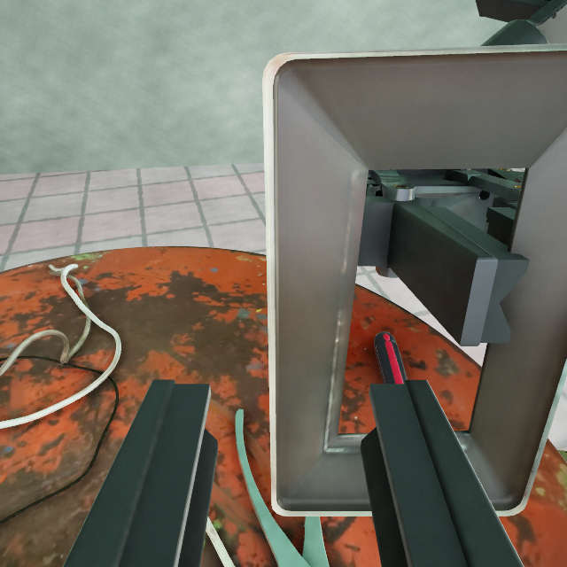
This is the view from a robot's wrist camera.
Of the cream cable seen at (221, 552) and the long cream cord seen at (19, 422), which lies nearer to the camera? The cream cable
Can you tell how far the slip joint pliers seen at (311, 534) is from the camera in inches? Approx. 10.3 inches
How much further from the camera does the surface at (403, 239) appear to be than the surface at (176, 392) in inches? Approx. 1.9 inches
If you stretched a string from the slip joint pliers seen at (311, 534) straight to the cream cable seen at (221, 552), how long would it be in inches? Approx. 2.2 inches
What's the distance from my viewpoint to the surface at (438, 244) in inches? Approx. 4.3 inches
Give me the depth of the surface at (283, 337). Answer in inches. Approx. 4.0 inches
